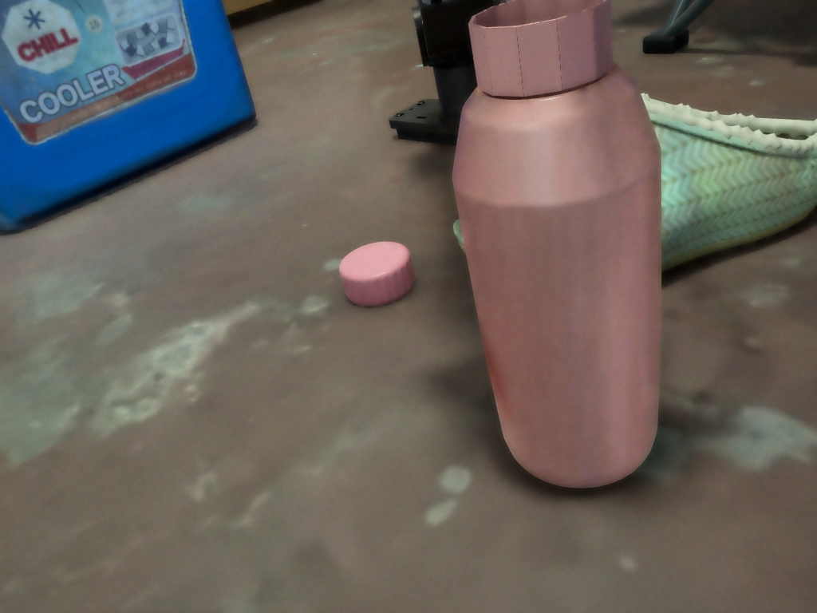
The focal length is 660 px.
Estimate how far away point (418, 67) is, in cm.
102.2
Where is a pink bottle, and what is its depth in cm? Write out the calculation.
Position in the image: (585, 421)
Endpoints: (464, 243), (661, 243)
Size in pixels = 661 - 464 = 197 px
True size ≈ 7.4 cm
Distance = focal length × true size / size in pixels = 660 × 7.4 / 197 = 24.8 cm
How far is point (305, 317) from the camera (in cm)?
48.2
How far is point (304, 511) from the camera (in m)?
0.330
